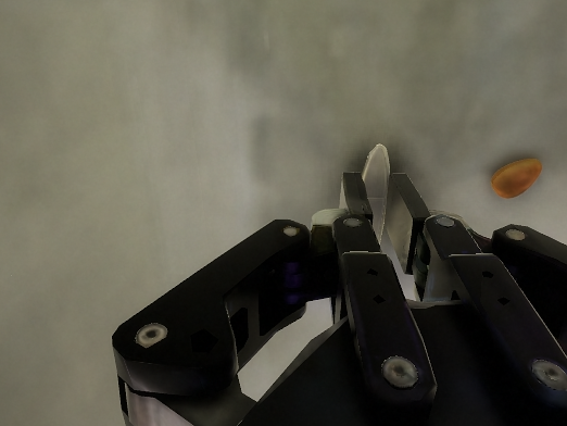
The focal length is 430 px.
### Say the depth of the surface at (236, 410). In centimeters, please. Roughly is fine. Write numbers in words.
Eight centimetres

### please estimate depth for the surface at (421, 395)
In centimeters, please. Roughly is fine. Write numbers in words.
Seven centimetres

### is the camera less than 30 centimetres away from the almond located at (508, 188)
(Y/N)
Y

### Could you estimate how far the surface at (503, 367) is from the camera (centimeters)? Roughly is fine. Write numbers in words.
Eight centimetres

### How far is the surface at (137, 397) from where the picture was taken (centimeters)? Roughly is fine. Write numbers in words.
Nine centimetres

### Estimate the distance between the camera and the surface at (551, 386). In centimeters, please. Roughly is fine. Write numbers in words.
Seven centimetres

